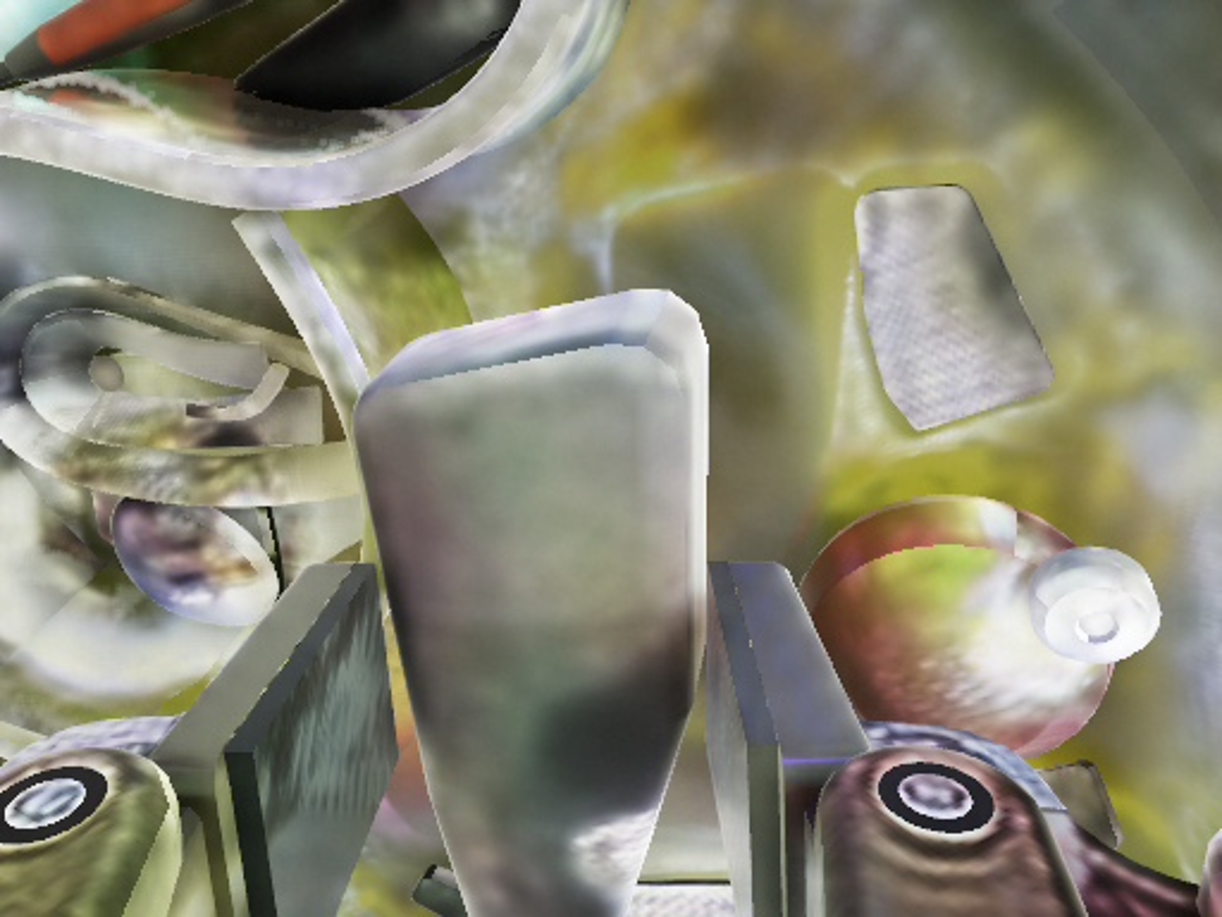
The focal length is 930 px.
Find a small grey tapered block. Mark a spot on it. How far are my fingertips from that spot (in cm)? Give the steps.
Where the fingertips would meet: at (550, 653), depth ≈ 9.7 cm
Small grey tapered block: at (932, 251), depth ≈ 12.5 cm
Forward = object depth − fingertip depth = 12.5 − 9.7 = 2.8 cm
Right of the fingertips ≈ 5.0 cm
Down from the fingertips ≈ -4.8 cm
Total distance = √(forward² + right² + down²) = √(2.8² + 5.0² + (-4.8)²) = 7.5 cm
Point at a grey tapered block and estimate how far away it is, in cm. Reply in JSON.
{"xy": [571, 708], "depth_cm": 9.0}
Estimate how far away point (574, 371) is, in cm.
7.2
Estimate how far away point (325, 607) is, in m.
0.082
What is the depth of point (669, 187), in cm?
13.2
